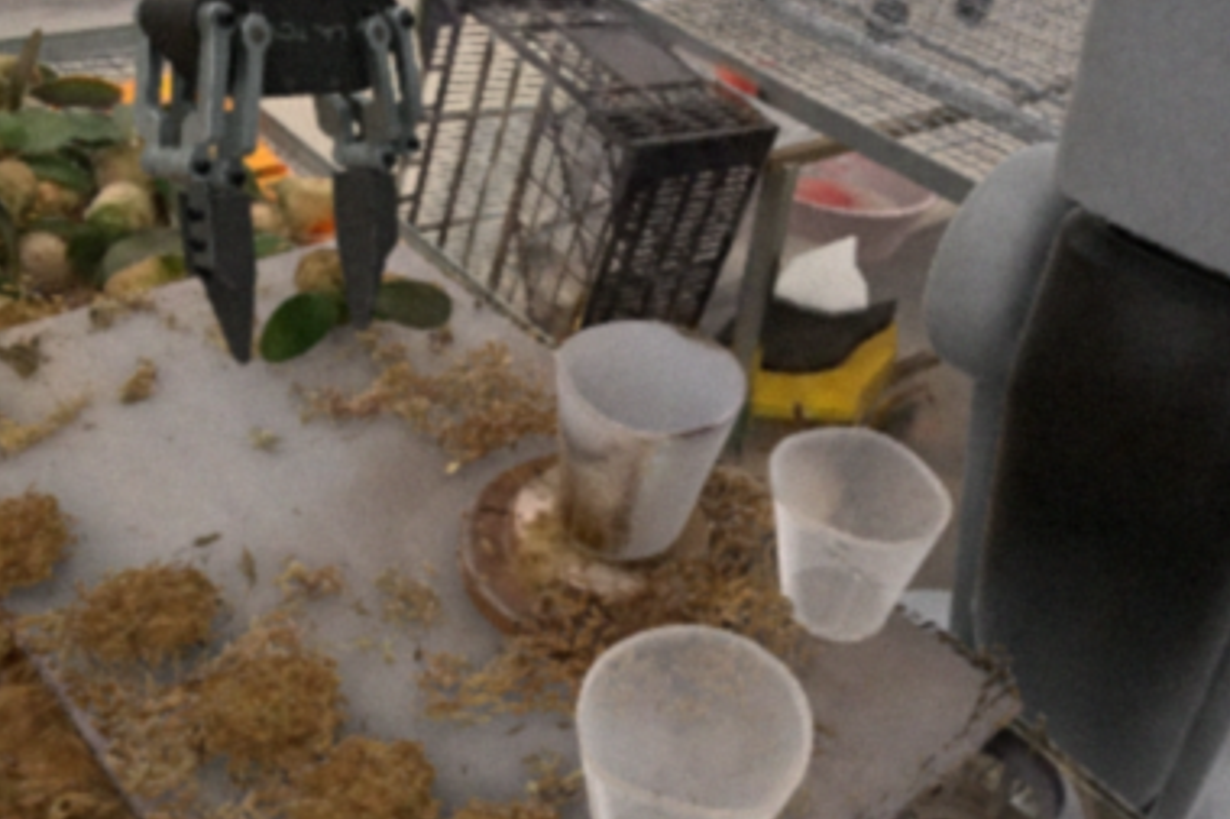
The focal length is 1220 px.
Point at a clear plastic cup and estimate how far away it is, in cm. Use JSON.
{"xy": [658, 723], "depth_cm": 44.6}
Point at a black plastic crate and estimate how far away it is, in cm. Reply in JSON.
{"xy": [652, 124], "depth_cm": 130.9}
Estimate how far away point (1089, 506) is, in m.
0.65
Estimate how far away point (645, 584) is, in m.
0.52
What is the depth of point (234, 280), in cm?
39.9
